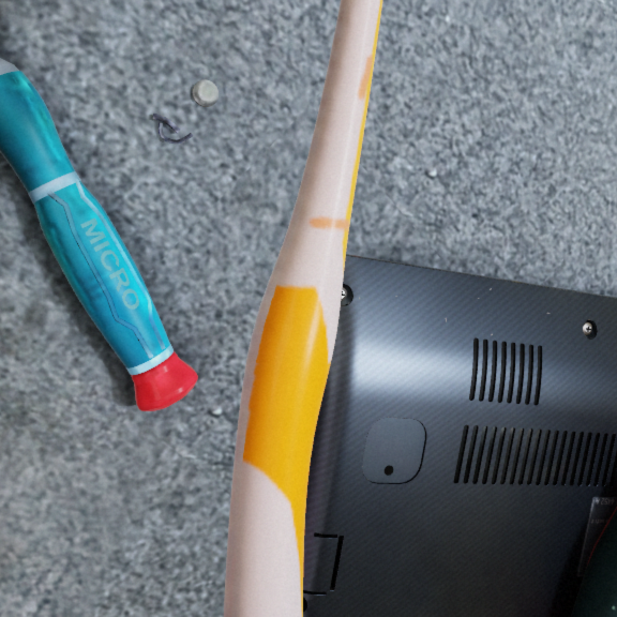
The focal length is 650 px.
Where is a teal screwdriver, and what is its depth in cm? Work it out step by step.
Position in the image: (104, 290)
Edges: (37, 213), (85, 186)
Size in the image = sqrt((85 - 37)^2 + (213 - 186)^2) = 55 px
Actual size ≈ 1.2 cm
Depth = focal length * actual size / size in the image = 650 * 1.2 / 55 = 14.2 cm
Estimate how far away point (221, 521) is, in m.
0.177
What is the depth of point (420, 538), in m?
0.176
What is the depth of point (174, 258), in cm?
16.3
